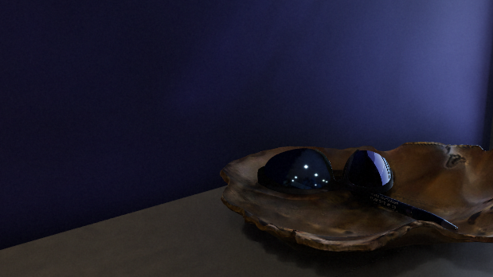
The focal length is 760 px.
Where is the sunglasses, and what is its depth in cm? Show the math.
Position in the image: (307, 164)
Edges: (258, 171), (391, 171)
Size in the image = 391 − 258 = 133 px
True size ≈ 13.4 cm
Distance from the camera = focal length × true size ÷ size in the image = 760 × 13.4 ÷ 133 = 76.6 cm
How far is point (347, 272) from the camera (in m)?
0.663
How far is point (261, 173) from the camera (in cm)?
74.5
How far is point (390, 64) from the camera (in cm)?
99.7
